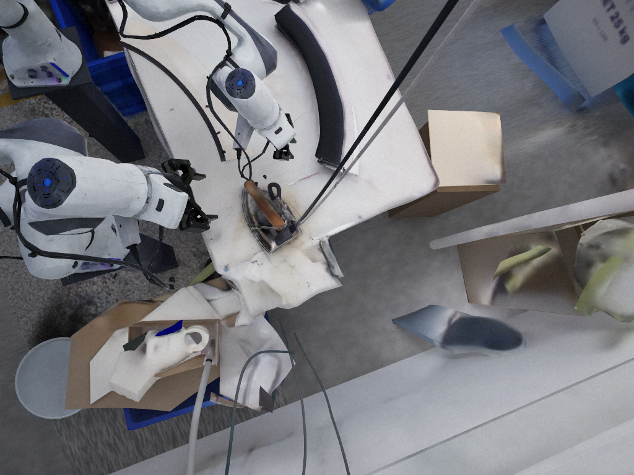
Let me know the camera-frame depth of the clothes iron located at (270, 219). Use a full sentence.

Relative to the camera, the clothes iron located at (270, 219) sits at a depth of 1.10 m.

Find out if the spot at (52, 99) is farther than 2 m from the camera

nope

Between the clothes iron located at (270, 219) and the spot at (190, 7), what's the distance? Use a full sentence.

distance from the clothes iron located at (270, 219) to the spot at (190, 7) is roughly 0.55 m

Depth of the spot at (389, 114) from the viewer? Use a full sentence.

The z-distance from the camera to the spot at (389, 114) is 0.72 m.

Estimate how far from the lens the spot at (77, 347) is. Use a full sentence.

The distance between the camera and the spot at (77, 347) comes out to 1.40 m.

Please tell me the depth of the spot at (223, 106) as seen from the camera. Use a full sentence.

The spot at (223, 106) appears at a camera distance of 1.25 m.

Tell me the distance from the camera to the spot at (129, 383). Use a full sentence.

The photo places the spot at (129, 383) at a depth of 1.23 m.

